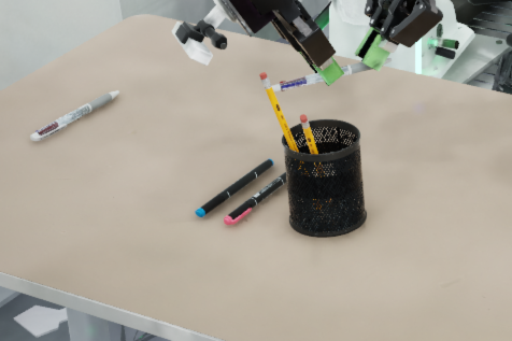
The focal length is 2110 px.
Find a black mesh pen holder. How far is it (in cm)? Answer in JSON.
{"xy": [341, 184], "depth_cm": 218.8}
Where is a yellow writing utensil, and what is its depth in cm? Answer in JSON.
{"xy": [289, 142], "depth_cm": 219.2}
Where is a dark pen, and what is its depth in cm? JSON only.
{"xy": [258, 169], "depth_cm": 233.7}
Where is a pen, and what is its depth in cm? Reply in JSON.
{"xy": [37, 135], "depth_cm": 246.2}
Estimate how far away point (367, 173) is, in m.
2.33
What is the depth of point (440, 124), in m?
2.43
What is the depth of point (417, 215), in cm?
223.8
